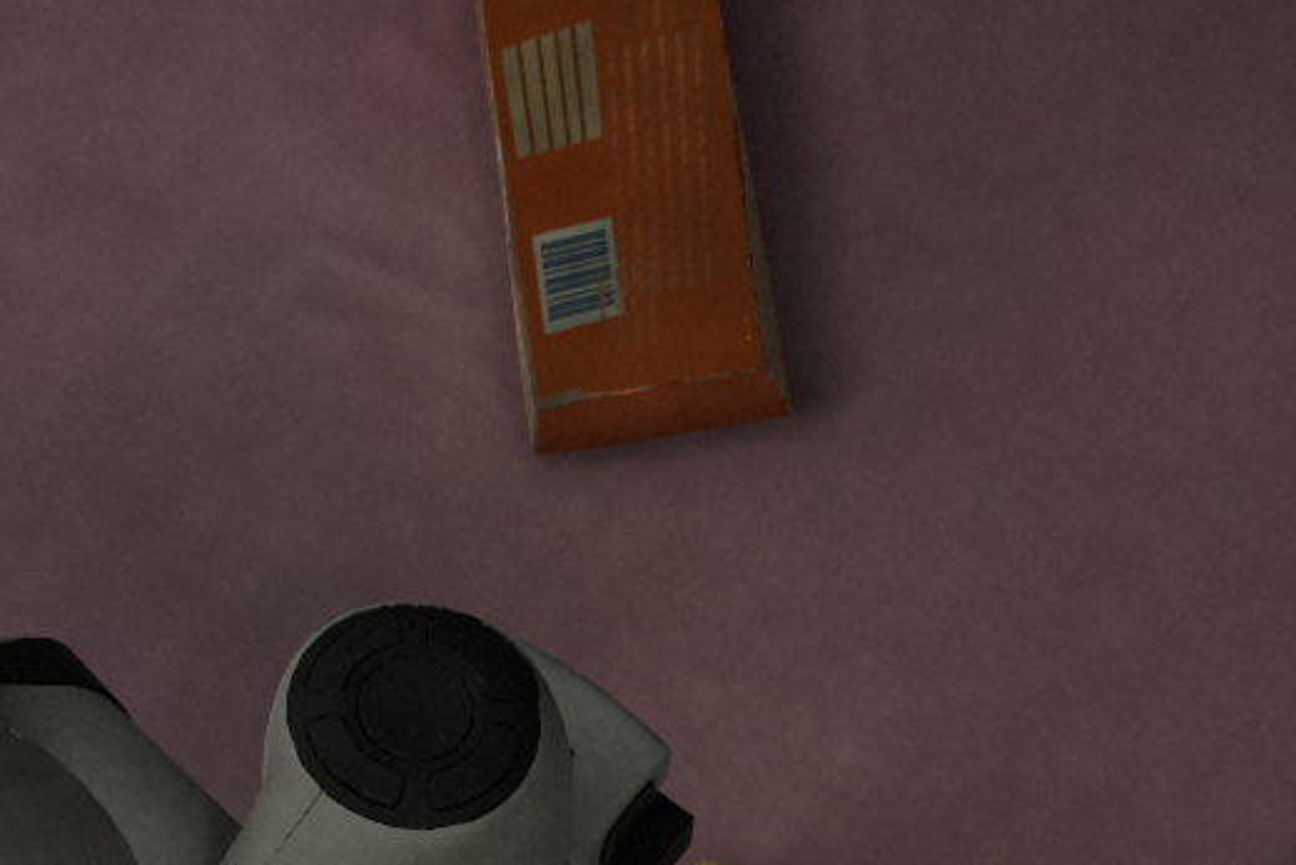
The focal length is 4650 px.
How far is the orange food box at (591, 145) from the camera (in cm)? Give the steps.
Physical span ~ 8.8 cm
Edges: (497, 161), (740, 120)
Span in the image = sqrt((740 - 497)**2 + (161 - 120)**2) = 246 px
Depth = focal length * physical span / span in the image = 4650 * 8.8 / 246 = 166.3 cm
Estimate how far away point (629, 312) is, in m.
1.629
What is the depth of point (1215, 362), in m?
1.657
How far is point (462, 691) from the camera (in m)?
1.250
